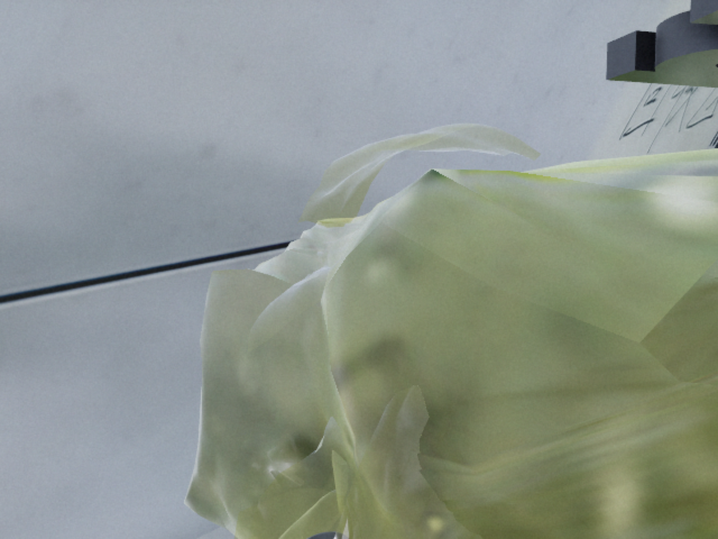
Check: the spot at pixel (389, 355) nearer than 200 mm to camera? yes
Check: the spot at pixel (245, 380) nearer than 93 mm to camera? no
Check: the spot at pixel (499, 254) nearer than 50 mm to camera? no
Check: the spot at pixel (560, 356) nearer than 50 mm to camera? no
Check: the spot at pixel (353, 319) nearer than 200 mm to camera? yes
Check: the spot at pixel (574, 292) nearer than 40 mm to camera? no
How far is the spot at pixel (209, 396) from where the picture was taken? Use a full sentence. Measured from the camera, the spot at pixel (209, 396) is 170 mm away.
